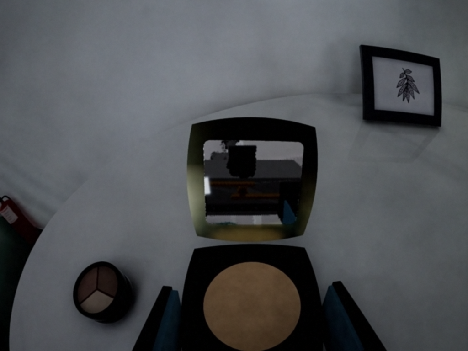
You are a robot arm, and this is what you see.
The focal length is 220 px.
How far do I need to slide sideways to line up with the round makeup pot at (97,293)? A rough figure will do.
left by 11cm
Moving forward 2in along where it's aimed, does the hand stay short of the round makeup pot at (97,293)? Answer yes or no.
no
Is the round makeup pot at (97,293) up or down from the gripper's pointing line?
down
